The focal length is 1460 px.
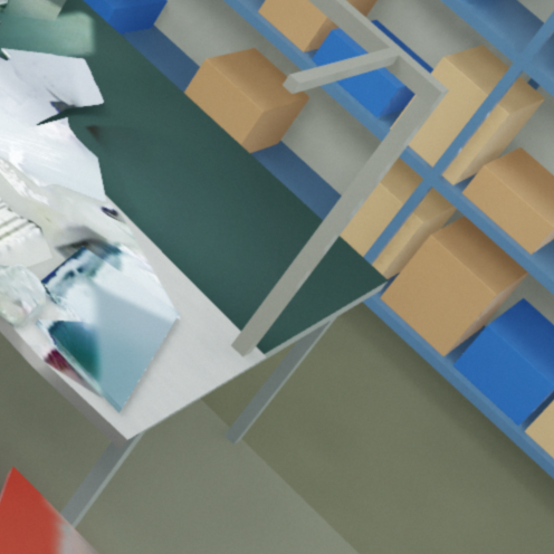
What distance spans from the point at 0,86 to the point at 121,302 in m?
0.764

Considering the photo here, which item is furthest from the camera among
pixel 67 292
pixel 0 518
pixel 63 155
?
pixel 63 155

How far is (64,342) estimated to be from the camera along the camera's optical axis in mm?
3042

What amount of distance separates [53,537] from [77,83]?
135.9 centimetres

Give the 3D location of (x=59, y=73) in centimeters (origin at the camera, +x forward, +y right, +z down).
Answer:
(386.1, -57.5, -53.9)

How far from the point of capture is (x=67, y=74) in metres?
3.875

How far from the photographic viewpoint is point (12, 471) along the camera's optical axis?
121.83 inches

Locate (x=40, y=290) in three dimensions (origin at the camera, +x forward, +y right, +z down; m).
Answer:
(3.104, -0.505, 0.030)

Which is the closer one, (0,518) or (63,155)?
(0,518)

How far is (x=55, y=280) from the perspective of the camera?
3.186 metres

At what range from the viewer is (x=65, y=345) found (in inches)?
119.54

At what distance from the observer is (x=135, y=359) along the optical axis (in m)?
3.136

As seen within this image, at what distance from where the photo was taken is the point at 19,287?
3.070m

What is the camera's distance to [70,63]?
12.855 ft

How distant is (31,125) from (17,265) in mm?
617

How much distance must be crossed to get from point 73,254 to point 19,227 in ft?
0.459

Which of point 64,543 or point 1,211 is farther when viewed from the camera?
point 1,211
